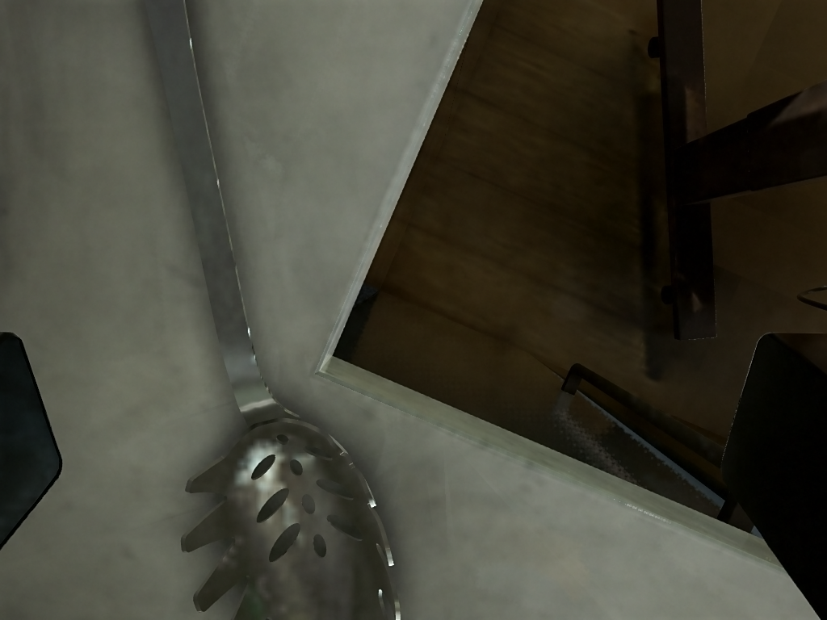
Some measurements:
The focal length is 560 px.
If I'm the end effector, what's the offset to the steel pasta server near (354, 589) from my fingertips?
Left: 1.8 centimeters, then down: 13.4 centimeters, then forward: 6.4 centimeters

If I'm the end effector, what's the offset to the surface at (443, 369) from my fingertips?
Right: 2.6 centimeters, then down: 17.9 centimeters, then forward: 28.3 centimeters

If I'm the end effector, what's the offset to the surface at (479, 395) from my fingertips?
Right: 4.6 centimeters, then down: 16.9 centimeters, then forward: 23.5 centimeters

If I'm the end effector, what's the offset to the surface at (239, 560) from my fingertips?
Left: 5.5 centimeters, then down: 11.8 centimeters, then forward: 6.3 centimeters

